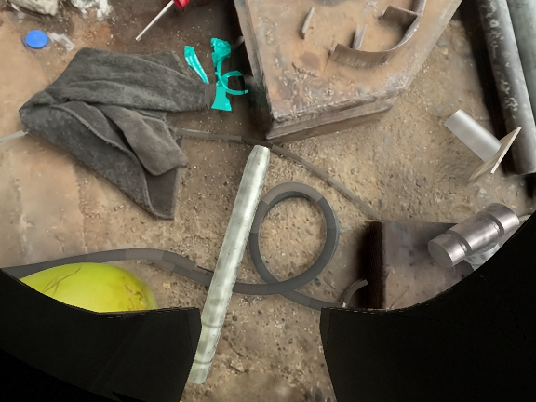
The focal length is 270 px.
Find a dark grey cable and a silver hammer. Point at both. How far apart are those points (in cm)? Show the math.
Dark grey cable: pixel (271, 287), depth ≈ 37.9 cm
Silver hammer: pixel (455, 245), depth ≈ 31.0 cm
Gap across the image ≈ 22.1 cm
Depth gap = 37.9 − 31.0 = 6.9 cm
Straight-line distance = √(gap across the image² + depth gap²) = √(22.1² + 6.9²) = 23.2 cm
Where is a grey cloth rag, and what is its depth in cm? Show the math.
Pixel: (113, 123)
Edge pixels: (63, 72), (188, 158)
Span in the image = √((188 − 63)² + (158 − 72)²) = 152 px
Physical span ≈ 21.2 cm
Depth = focal length × physical span / span in the image = 270 × 21.2 / 152 = 37.7 cm
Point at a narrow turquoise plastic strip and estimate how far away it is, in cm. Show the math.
Pixel: (198, 69)
Edge pixels: (185, 45), (203, 82)
Span in the image = √((203 − 185)² + (82 − 45)²) = 41 px
Physical span ≈ 6.3 cm
Depth = focal length × physical span / span in the image = 270 × 6.3 / 41 = 41.5 cm
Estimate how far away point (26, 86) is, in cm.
41.2
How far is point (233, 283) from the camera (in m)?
0.383
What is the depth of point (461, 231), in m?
0.317
